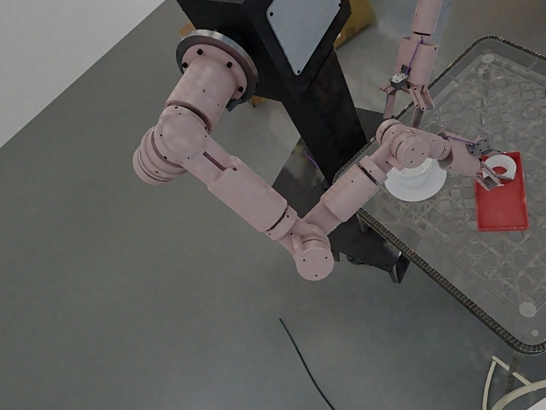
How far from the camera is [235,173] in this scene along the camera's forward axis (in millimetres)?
697

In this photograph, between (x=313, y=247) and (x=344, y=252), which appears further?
(x=344, y=252)

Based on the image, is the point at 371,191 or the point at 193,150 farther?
the point at 371,191

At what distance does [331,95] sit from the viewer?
112.0cm

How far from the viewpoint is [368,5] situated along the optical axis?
7.199ft

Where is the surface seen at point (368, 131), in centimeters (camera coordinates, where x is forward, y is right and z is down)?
(160.4, 36.3, -27.8)

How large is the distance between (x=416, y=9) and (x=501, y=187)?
44.7 cm

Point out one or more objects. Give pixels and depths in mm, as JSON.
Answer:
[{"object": "gold wire chair", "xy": [504, 400], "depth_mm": 916}, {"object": "white tape roll", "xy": [509, 166], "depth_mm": 936}]

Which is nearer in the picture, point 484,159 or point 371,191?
point 371,191

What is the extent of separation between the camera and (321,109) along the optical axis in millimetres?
1105

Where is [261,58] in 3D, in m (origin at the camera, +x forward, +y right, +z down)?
(0.875, -0.022, -0.298)

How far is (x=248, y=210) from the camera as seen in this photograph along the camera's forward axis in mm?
716

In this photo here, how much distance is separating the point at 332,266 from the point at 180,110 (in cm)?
37.4

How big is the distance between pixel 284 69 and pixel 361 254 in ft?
2.365

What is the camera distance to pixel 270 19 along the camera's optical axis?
814 millimetres

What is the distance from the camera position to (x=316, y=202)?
155.4cm

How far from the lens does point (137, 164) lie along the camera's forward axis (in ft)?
2.500

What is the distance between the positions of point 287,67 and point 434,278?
589mm
